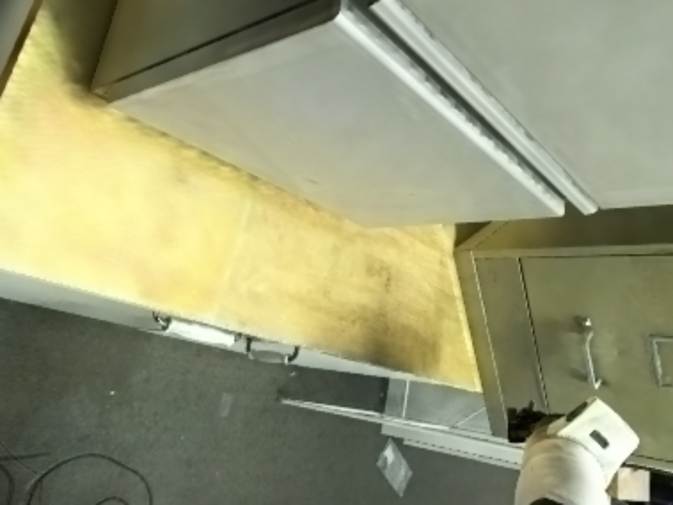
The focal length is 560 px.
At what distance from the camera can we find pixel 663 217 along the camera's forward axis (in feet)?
2.935

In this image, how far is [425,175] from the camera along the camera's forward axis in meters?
0.531

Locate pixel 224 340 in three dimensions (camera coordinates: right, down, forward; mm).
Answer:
(-141, 109, 740)

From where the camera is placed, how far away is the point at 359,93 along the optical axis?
0.394 m

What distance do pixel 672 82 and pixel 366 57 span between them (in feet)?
0.621

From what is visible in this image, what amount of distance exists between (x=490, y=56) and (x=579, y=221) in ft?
2.468

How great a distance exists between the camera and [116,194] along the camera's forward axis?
546 millimetres

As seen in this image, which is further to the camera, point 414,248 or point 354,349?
point 414,248

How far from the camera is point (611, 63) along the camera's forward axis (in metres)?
0.316

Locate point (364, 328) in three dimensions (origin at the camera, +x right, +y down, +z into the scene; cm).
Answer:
(4.4, 10.6, 82.4)

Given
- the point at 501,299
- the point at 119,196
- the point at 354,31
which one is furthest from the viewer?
the point at 501,299

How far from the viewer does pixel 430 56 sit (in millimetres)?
335

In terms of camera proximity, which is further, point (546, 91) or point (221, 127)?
point (221, 127)

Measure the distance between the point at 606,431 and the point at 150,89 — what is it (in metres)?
0.580

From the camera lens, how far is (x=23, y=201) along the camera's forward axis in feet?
1.594

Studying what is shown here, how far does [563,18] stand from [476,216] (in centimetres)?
35.8

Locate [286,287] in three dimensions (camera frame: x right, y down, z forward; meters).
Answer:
(-0.060, 0.040, 0.710)

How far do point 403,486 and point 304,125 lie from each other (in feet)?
7.416

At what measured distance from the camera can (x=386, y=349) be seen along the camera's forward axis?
2.826 feet

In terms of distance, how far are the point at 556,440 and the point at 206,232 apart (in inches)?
17.54

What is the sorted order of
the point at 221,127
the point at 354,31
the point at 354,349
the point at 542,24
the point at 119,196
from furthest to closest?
the point at 354,349
the point at 119,196
the point at 221,127
the point at 354,31
the point at 542,24

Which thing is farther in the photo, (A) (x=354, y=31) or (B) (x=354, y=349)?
(B) (x=354, y=349)

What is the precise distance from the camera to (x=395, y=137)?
0.459 m
